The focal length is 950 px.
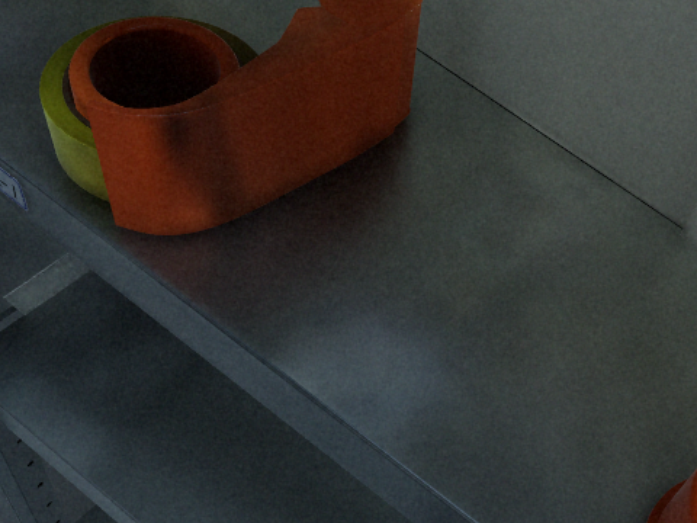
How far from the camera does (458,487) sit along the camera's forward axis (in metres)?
0.376

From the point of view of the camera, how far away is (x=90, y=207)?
1.493ft

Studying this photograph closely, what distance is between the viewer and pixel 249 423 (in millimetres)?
830

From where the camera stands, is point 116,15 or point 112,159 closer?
point 112,159

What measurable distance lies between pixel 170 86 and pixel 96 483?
41.6 centimetres

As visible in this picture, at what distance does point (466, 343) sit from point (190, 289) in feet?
0.401

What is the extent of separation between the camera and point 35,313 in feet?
2.918

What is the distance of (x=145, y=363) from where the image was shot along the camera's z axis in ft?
2.829

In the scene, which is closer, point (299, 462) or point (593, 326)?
point (593, 326)

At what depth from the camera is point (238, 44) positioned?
472mm

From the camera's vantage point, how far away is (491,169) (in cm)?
48.9

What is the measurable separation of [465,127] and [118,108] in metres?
0.189

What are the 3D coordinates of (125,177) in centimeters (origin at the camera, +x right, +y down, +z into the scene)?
(-9.1, -3.4, 41.9)

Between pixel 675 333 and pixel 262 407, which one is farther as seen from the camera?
pixel 262 407

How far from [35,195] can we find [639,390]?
0.951ft

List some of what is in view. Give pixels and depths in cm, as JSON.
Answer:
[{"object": "orange tape dispenser", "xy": [219, 159], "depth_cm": 42.0}]

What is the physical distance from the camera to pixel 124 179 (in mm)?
420

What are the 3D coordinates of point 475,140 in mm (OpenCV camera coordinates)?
(67, -63, 501)
